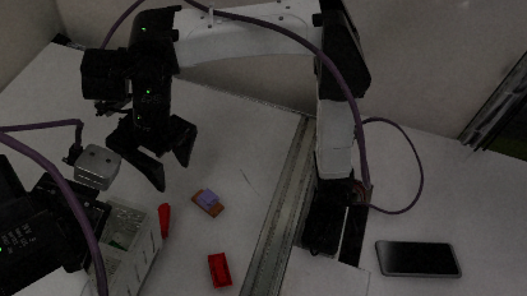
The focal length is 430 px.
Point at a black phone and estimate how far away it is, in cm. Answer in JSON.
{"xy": [393, 255], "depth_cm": 82.3}
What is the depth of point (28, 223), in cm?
32.6
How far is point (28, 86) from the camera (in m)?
1.07
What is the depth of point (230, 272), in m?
0.80
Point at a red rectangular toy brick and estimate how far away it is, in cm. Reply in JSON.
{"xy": [217, 274], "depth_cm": 77.6}
